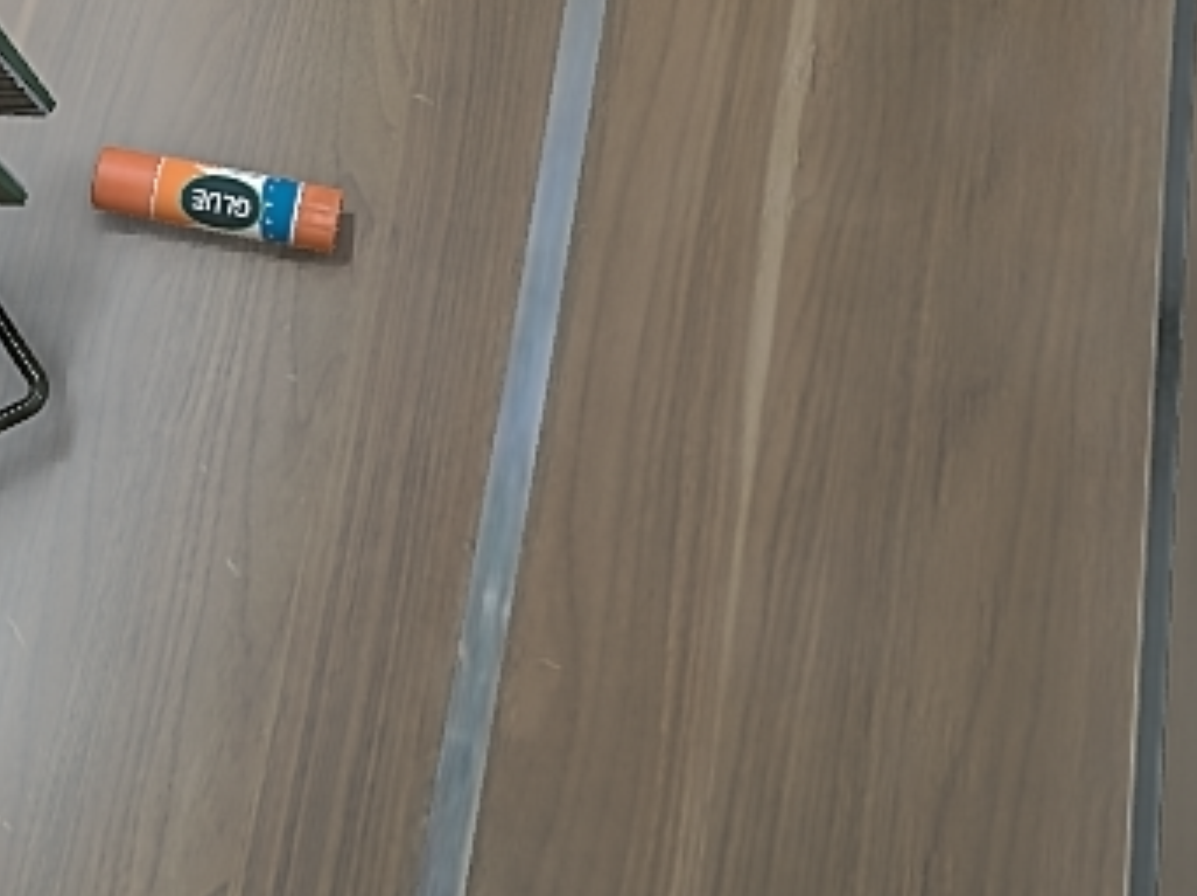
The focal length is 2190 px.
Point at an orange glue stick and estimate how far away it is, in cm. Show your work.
Pixel: (288, 211)
Endpoints: (154, 187), (339, 222)
Size in the image = √((339 − 154)² + (222 − 187)²) = 188 px
True size ≈ 7.9 cm
Distance = focal length × true size / size in the image = 2190 × 7.9 / 188 = 92.0 cm
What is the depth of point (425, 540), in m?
0.893
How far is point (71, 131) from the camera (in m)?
0.953
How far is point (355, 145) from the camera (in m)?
0.961
